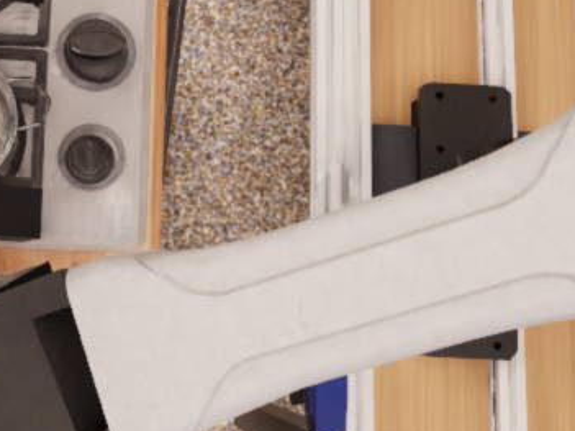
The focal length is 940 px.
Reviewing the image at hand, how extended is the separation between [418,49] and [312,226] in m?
0.49

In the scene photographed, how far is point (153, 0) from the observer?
0.70 metres

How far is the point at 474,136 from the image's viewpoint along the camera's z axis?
722mm

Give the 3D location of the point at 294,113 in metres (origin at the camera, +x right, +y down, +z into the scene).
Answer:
(0.005, -0.137, 1.276)

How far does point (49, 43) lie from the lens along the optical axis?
673mm

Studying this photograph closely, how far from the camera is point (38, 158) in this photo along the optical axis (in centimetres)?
65.2

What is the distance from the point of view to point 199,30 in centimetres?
126.0

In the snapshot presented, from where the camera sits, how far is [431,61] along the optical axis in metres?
0.75

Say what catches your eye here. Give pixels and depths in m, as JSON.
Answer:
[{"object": "stove knob", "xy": [89, 53], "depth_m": 0.656}]

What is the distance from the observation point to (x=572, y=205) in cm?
26.8

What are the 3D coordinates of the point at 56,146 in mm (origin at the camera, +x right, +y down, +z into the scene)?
(-167, -50, 666)

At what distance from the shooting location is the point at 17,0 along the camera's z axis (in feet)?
2.16
